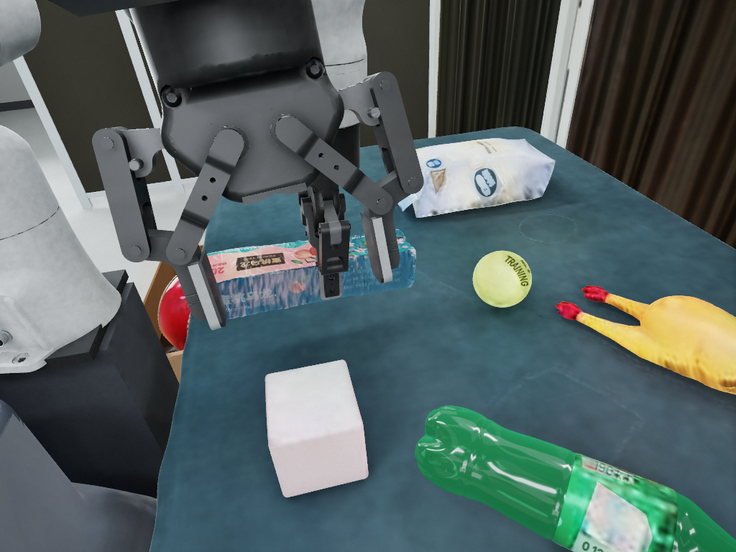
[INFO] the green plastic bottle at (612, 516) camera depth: 11 inches
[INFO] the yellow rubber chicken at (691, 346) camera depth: 16 inches
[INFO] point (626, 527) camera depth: 11 inches
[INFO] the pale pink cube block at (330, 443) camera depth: 13 inches
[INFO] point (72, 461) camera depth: 25 inches
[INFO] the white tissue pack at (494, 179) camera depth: 28 inches
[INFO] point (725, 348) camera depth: 16 inches
